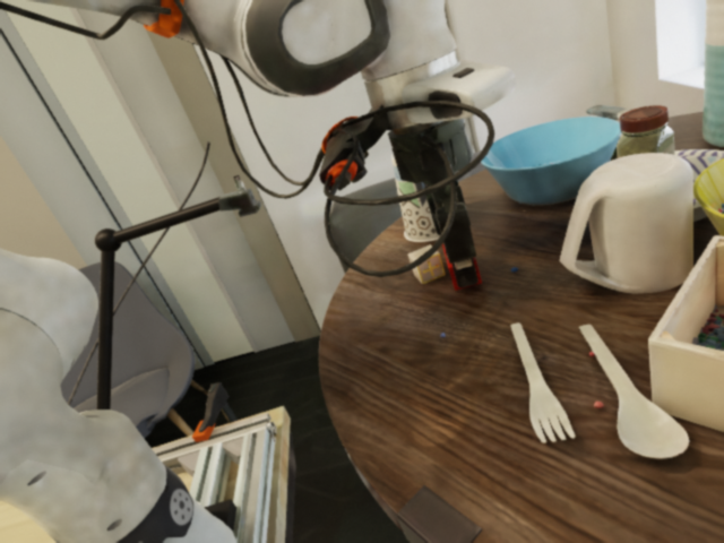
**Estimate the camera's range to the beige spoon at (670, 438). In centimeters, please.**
30.3

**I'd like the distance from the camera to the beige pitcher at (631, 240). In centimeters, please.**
40.7

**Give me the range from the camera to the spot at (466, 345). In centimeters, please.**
44.6

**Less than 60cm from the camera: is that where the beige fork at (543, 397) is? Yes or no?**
yes

